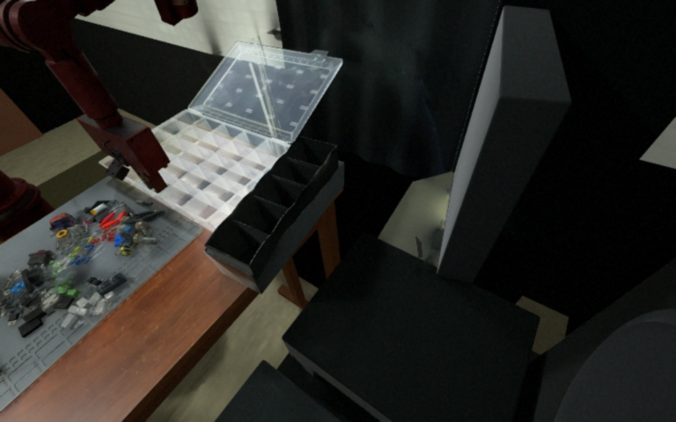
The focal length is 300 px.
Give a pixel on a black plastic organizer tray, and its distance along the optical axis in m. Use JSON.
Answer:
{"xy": [317, 175], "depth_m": 0.503}

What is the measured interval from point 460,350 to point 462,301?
0.259ft

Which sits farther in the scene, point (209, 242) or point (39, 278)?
point (39, 278)

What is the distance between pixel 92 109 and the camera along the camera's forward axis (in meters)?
0.457

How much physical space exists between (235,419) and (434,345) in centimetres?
29.3

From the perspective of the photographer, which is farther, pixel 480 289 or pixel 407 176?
pixel 407 176

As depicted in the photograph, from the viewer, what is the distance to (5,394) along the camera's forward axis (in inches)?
15.57

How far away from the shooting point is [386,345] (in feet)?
1.493

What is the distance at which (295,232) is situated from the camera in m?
0.494

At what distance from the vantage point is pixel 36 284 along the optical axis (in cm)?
49.6

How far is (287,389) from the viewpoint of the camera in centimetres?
42.1

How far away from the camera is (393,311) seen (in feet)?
1.606

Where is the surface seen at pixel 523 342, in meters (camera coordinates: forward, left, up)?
(0.447, -0.272, -0.193)

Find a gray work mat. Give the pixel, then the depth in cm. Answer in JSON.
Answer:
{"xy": [40, 346], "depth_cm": 43.3}

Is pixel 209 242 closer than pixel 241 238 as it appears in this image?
Yes

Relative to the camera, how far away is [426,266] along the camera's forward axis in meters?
0.540

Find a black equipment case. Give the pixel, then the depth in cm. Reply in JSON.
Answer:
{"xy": [402, 321], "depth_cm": 47.8}

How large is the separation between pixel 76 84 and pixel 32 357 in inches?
15.23

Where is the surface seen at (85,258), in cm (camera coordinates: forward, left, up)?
(52.6, 43.6, -8.3)

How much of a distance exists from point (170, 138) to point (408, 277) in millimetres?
601
